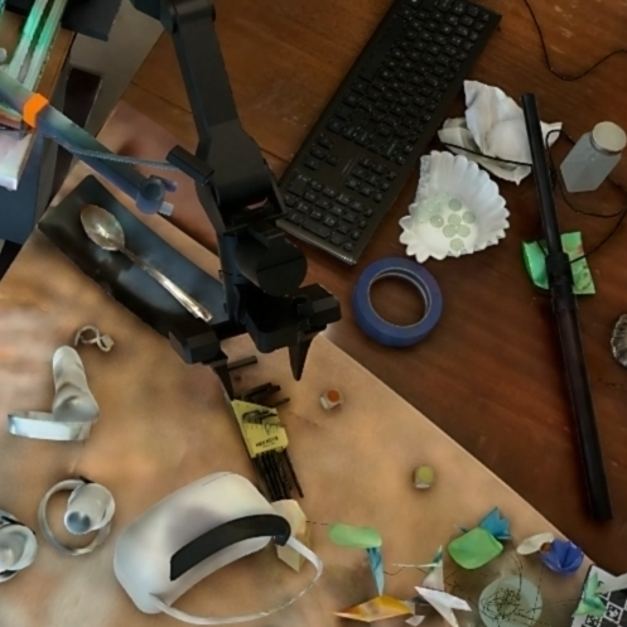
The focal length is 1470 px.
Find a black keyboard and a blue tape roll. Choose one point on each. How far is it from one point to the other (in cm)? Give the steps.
Black keyboard: at (438, 61), depth: about 196.9 cm
Blue tape roll: at (401, 271), depth: about 183.8 cm
Gap in the image plane: about 29.4 cm
Depth gap = 196.9 - 183.8 = 13.1 cm
Straight-line distance = sqrt(gap in the image plane^2 + depth gap^2) = sqrt(29.4^2 + 13.1^2) = 32.2 cm
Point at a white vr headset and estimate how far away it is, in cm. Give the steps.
Pixel: (221, 536)
Edge pixels: (145, 611), (276, 513)
Span in the image = sqrt((276 - 145)^2 + (611 - 513)^2) = 164 px
Real span: about 18.0 cm
Distance from the camera = focal length * real span / span in the image = 1470 * 18.0 / 164 = 161.3 cm
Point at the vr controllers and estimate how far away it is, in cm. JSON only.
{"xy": [68, 380], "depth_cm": 168.8}
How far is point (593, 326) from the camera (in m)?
1.859
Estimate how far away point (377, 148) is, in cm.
190.4
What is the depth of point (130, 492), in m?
1.698
